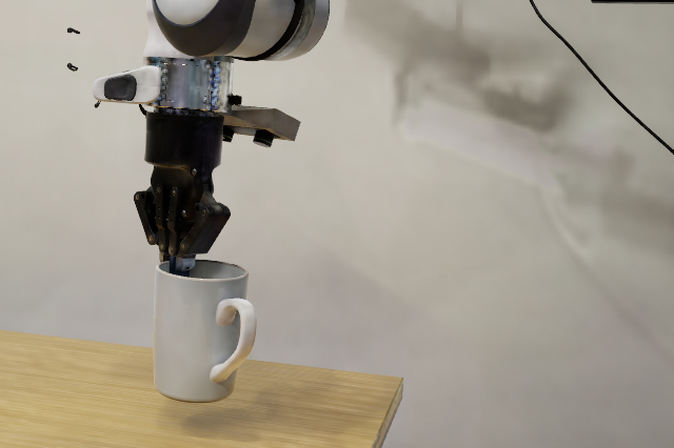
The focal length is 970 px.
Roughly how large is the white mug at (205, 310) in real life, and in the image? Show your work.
Real size: about 14.5 cm
Endpoints: (205, 260), (205, 402)
Size in pixels = 402 - 260 = 142 px
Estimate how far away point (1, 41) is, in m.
1.396
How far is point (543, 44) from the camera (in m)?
1.210
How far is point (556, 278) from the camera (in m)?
1.242
